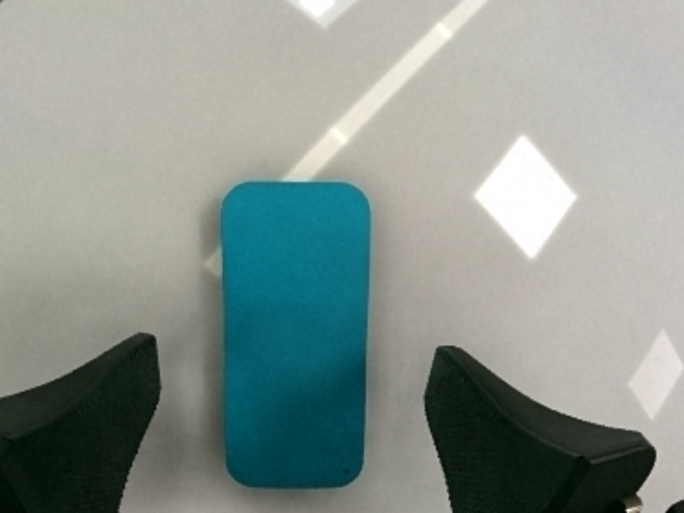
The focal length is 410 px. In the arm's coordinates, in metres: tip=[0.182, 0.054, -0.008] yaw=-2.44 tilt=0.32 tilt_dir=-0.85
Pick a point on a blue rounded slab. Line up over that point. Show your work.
Blue rounded slab: pixel (291, 396)
Going straight down, the gripper lands at: (294, 355)
Error right in the image ≈ 0.000 m
Error up in the image ≈ -0.014 m
Image right, in the arm's axes = (cos(yaw), sin(yaw)) = (cos(-2.44), sin(-2.44)) = (-0.764, -0.645)
Image up, in the arm's axes = (-sin(yaw), cos(yaw)) = (0.645, -0.764)
Move = error right · image right + error up · image up = 0.000 · (-0.764, -0.645) + (-0.014) · (0.645, -0.764) = (-0.009, 0.011) m
Target = tip + move = (0.182, 0.054) + (-0.009, 0.011) = (0.173, 0.065) m
Distance to move = √((-0.009)² + 0.011²) = 0.014 m
Lined up before moving (within 0.02 m)? 0.014 < 0.02, so yes
